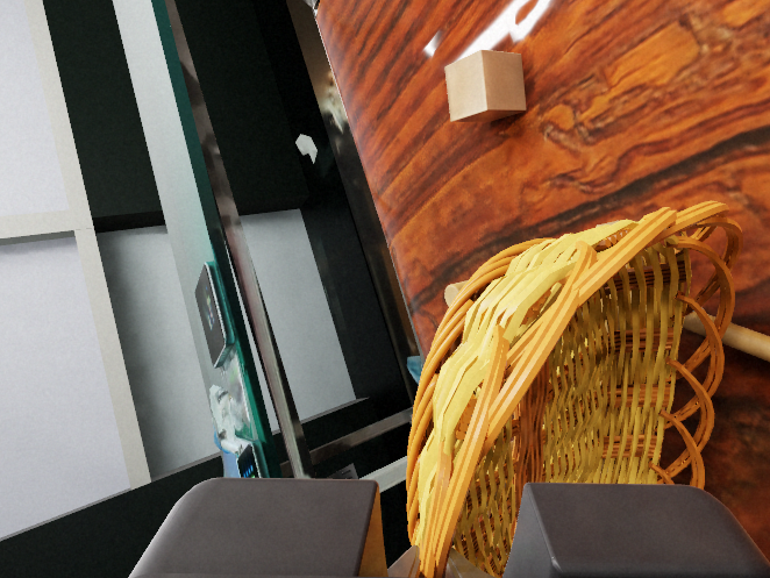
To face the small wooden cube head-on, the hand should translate 3.2 cm right and 13.8 cm up.
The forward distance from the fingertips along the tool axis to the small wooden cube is 14.8 cm.
